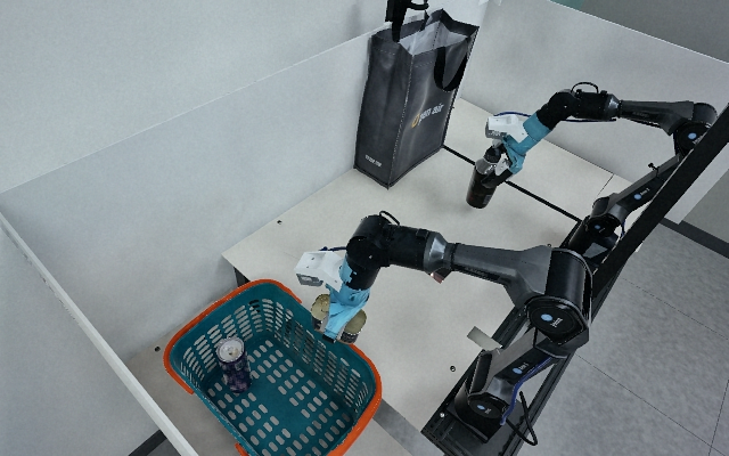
how about the purple can near x=236, y=350, is it farther than 65 centimeters from the camera
Answer: yep
Is the teal basket near x=358, y=424 nearer the camera than the gray bag near x=415, y=120, or is it the reverse?
Answer: the teal basket
Where along the depth axis is point x=632, y=395, counting from the camera? A rough figure will do.
Answer: 182 centimeters
How much farther than point x=394, y=344 is the black capped bottle near x=481, y=192 from the camera? A rough figure will do.
Answer: 20 centimeters
Check whether the distance from the camera to point x=533, y=392 is below 140 centimeters.
Answer: nope
How far is point x=51, y=245 from where the picture was taken? A rough figure will do.
Answer: 70 centimeters
depth from camera for point x=418, y=224
A rough figure will do.
Answer: 118 centimeters
Work out how far point x=385, y=318 is from the camera's viewpoint. A rough figure will do.
Answer: 97 centimeters
